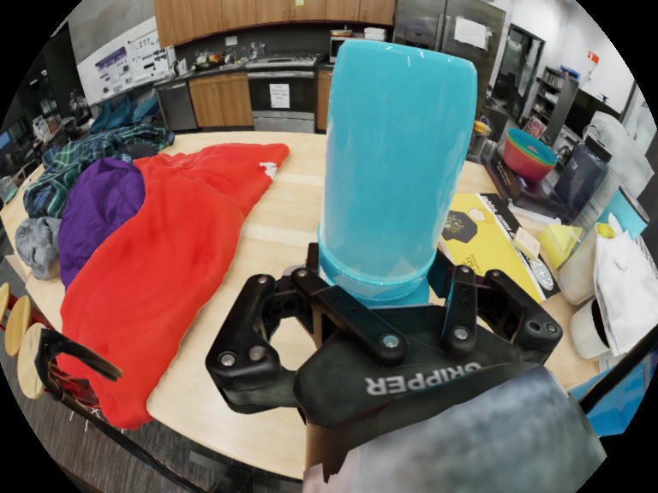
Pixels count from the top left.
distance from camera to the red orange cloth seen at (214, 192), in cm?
Somewhere near 31.8 centimetres.
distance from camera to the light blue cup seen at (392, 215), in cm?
Somewhere near 8.8 centimetres.
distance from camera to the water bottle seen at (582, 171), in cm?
Somewhere near 26.7 centimetres.
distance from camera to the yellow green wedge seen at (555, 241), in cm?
Somewhere near 28.7 centimetres.
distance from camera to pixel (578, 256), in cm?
Somewhere near 22.2 centimetres.
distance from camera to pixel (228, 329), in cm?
Somewhere near 7.6 centimetres.
